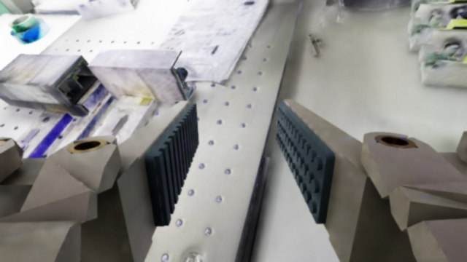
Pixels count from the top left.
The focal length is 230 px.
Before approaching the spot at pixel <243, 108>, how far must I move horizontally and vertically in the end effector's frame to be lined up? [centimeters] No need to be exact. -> Right 1 centimeter, then down 3 centimeters.
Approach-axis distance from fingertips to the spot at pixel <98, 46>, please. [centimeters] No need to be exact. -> Approximately 29 centimeters.
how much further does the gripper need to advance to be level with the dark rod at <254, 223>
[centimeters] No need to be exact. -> Approximately 4 centimeters.
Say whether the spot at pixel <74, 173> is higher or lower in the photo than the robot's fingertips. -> The spot at pixel <74, 173> is lower in the photo.
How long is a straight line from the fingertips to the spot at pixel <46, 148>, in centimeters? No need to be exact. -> Approximately 25 centimeters.
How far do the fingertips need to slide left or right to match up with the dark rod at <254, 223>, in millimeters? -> Right 15 millimeters.
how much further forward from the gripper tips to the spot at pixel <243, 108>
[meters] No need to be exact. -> Approximately 0.14 meters.
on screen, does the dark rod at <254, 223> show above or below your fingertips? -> The dark rod at <254, 223> appears below the fingertips in the photo.
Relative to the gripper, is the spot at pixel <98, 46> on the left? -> Yes.
